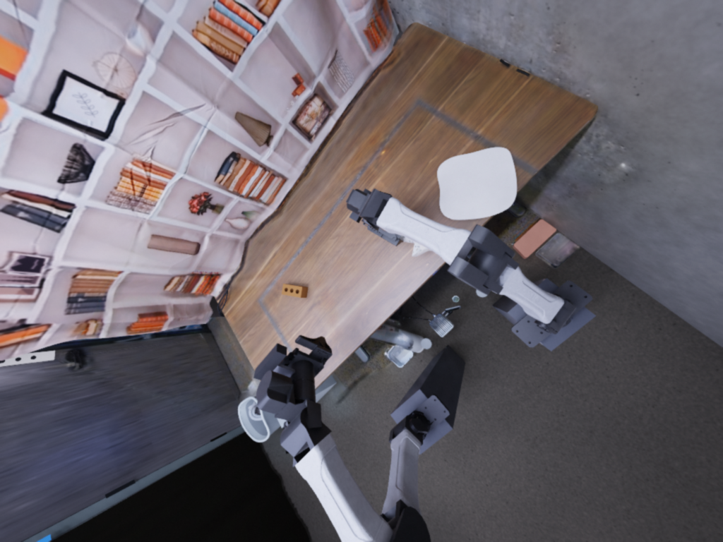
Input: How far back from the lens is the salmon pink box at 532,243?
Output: Around 139.4 centimeters.
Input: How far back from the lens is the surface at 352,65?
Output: Around 89.1 centimeters.
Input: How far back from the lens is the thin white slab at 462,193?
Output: Around 80.2 centimeters.
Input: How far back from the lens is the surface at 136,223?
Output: Around 79.9 centimeters.
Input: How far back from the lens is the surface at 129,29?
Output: Around 51.8 centimeters.
